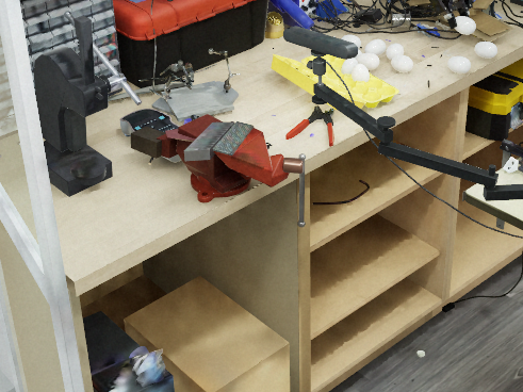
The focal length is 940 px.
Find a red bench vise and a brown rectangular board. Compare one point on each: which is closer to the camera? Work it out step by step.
Red bench vise: pixel (202, 142), depth ~ 196.4 cm
Brown rectangular board: pixel (480, 17), depth ~ 269.0 cm
Comparison: 196.4 < 269.0
Closer: red bench vise
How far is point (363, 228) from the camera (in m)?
2.932
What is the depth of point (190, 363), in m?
2.464
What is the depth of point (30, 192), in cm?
142.6
